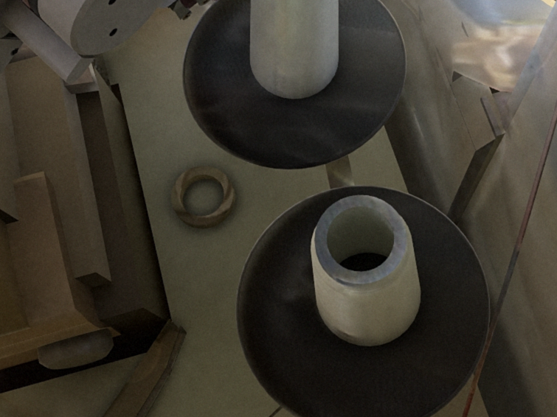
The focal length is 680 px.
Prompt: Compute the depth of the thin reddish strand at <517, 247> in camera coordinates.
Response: about 34.0 cm

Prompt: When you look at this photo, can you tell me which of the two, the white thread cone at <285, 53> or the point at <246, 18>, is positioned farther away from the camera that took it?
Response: the point at <246, 18>

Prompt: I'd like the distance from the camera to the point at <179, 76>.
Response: about 67.2 cm

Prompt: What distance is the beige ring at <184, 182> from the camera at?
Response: about 62.3 cm

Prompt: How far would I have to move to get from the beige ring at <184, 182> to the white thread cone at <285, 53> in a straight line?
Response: about 30.3 cm

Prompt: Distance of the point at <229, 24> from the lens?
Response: about 40.2 cm

